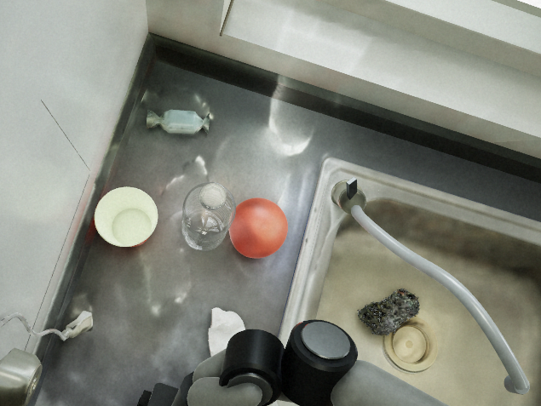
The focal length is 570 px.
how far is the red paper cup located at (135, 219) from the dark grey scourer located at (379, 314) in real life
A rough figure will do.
43 cm.
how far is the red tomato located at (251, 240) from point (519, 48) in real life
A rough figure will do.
44 cm.
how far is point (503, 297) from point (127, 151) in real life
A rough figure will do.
70 cm.
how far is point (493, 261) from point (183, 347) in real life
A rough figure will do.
56 cm.
